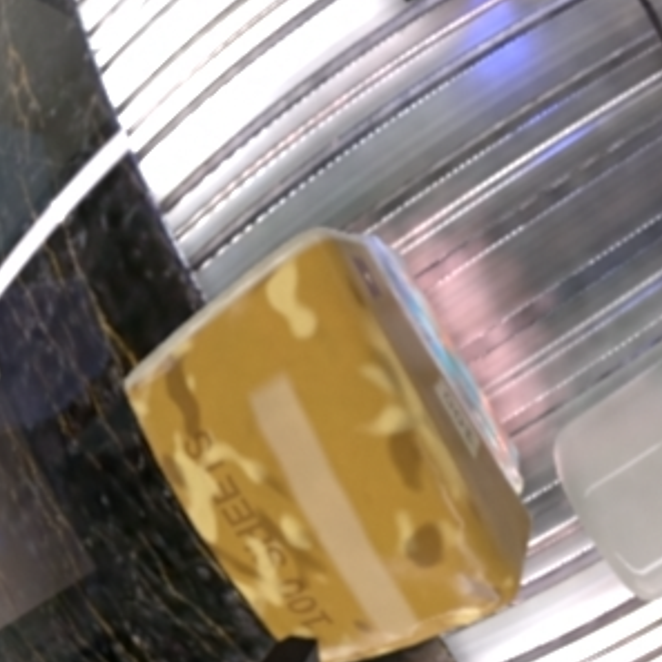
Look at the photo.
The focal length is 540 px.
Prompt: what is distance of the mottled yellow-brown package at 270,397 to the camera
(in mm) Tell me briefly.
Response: 144 mm, roughly.

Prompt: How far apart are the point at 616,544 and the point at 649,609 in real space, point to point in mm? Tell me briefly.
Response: My estimate is 119 mm.

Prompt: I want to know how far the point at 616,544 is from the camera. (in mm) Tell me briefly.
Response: I'd estimate 152 mm.

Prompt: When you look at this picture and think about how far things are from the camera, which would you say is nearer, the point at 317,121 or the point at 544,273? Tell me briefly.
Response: That would be the point at 544,273.

